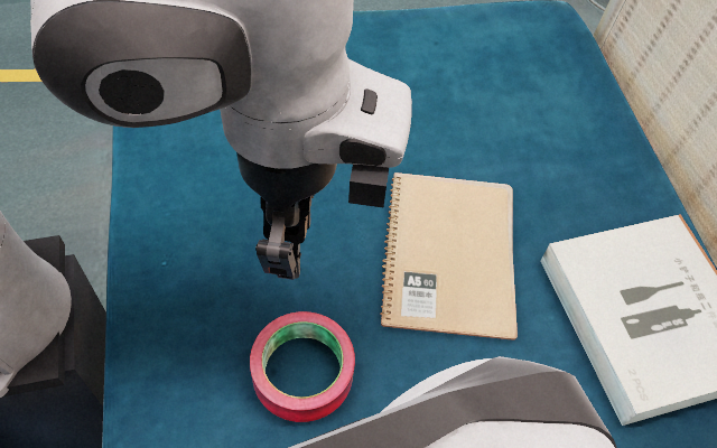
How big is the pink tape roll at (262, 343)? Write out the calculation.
Real size: about 11.0 cm
Opposite edges: (302, 311), (302, 422)
Apparent size = 422 - 311 = 111 px
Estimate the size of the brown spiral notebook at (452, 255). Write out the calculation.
Real size: about 15.1 cm
Opposite edges: (384, 249), (513, 262)
Apparent size = sqrt((513 - 384)^2 + (262 - 249)^2) = 130 px
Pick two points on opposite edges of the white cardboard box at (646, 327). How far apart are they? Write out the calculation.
Real size: about 20.9 cm
Opposite edges: (618, 228), (671, 411)
Apparent size = sqrt((671 - 618)^2 + (411 - 228)^2) = 191 px
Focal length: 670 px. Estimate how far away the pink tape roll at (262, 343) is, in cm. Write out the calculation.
Depth = focal length * real size / apparent size = 670 * 11.0 / 111 = 66.4 cm
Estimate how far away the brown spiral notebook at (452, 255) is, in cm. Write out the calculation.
Depth = focal length * real size / apparent size = 670 * 15.1 / 130 = 77.8 cm
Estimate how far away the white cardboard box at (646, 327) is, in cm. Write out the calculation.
Depth = focal length * real size / apparent size = 670 * 20.9 / 191 = 73.3 cm
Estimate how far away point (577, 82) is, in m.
0.96
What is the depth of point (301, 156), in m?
0.44
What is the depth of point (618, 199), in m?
0.84
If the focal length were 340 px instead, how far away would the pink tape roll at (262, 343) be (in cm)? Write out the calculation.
Depth = focal length * real size / apparent size = 340 * 11.0 / 111 = 33.7 cm
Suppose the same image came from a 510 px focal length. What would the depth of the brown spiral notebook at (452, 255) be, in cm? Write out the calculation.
Depth = focal length * real size / apparent size = 510 * 15.1 / 130 = 59.2 cm
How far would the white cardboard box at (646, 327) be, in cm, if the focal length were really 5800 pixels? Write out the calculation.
Depth = focal length * real size / apparent size = 5800 * 20.9 / 191 = 634.7 cm
